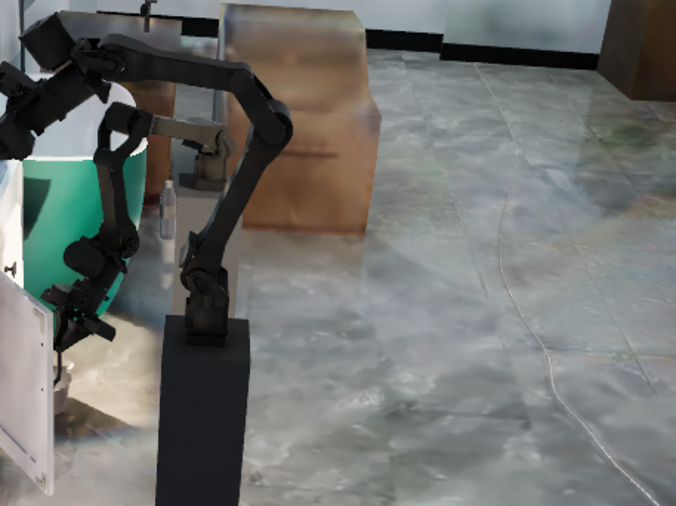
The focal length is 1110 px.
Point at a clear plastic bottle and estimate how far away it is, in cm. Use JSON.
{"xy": [170, 210], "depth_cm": 395.3}
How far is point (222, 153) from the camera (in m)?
2.320
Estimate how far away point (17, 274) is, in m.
2.627
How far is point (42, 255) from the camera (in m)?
3.019
